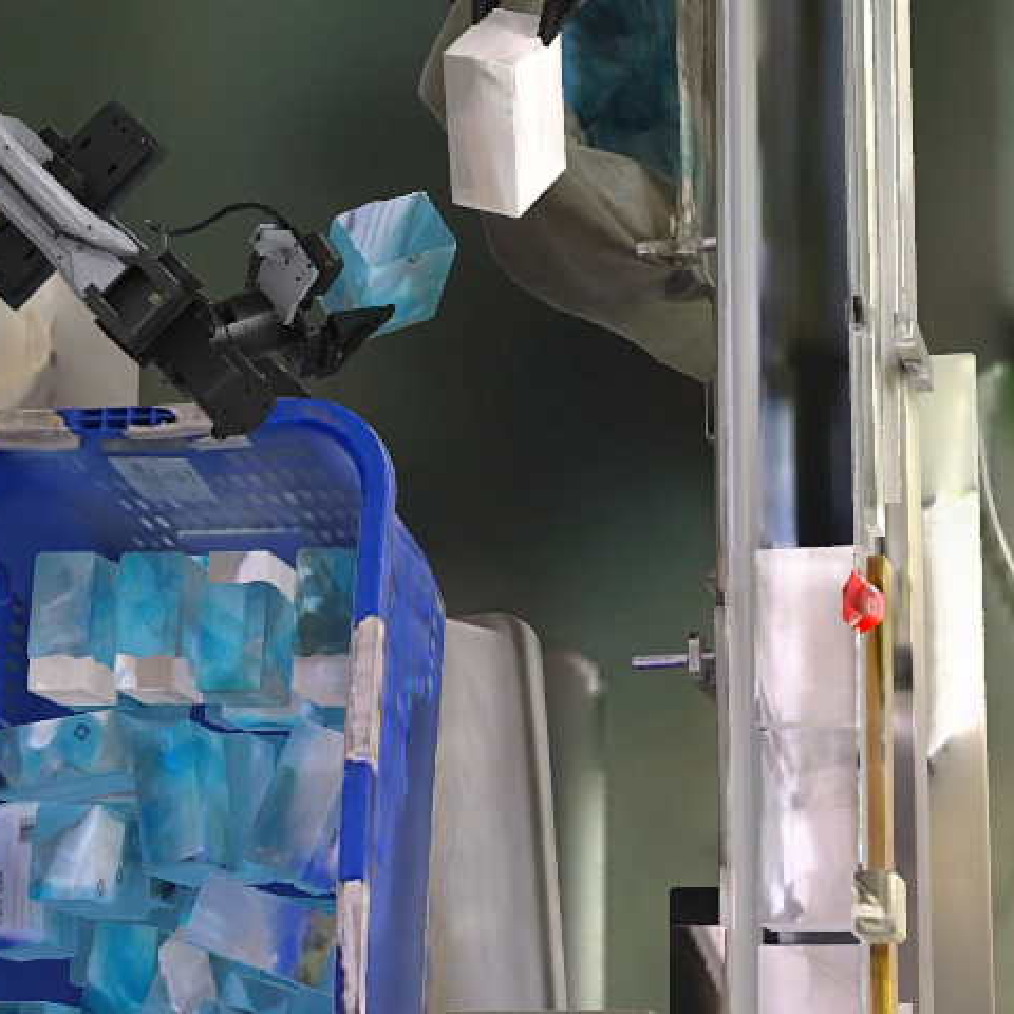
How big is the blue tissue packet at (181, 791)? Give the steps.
True span ≈ 15.7 cm
Endpoints: (175, 722), (190, 882)
Apparent span = √((190 - 175)² + (882 - 722)²) = 161 px
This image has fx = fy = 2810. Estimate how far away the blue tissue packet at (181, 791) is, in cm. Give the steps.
Depth = focal length · true span / apparent span = 2810 · 15.7 / 161 = 274.0 cm
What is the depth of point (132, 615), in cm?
272.0
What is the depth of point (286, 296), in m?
2.367
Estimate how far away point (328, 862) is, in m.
2.602
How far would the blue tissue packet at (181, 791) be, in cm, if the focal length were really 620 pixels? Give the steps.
Depth = focal length · true span / apparent span = 620 · 15.7 / 161 = 60.5 cm
